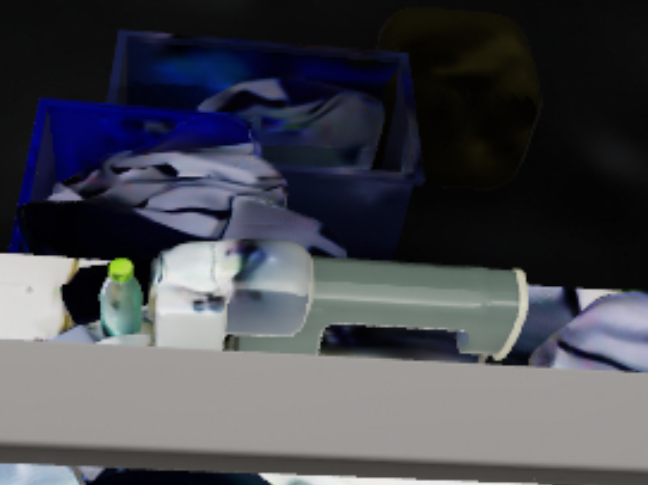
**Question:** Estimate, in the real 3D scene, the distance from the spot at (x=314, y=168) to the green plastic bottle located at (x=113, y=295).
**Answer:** 3.3ft

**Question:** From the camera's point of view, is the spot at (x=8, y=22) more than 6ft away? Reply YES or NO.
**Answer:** YES

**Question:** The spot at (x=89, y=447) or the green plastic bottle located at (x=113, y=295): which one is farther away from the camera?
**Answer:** the green plastic bottle located at (x=113, y=295)

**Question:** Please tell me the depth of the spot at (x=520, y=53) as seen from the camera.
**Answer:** 9.9ft

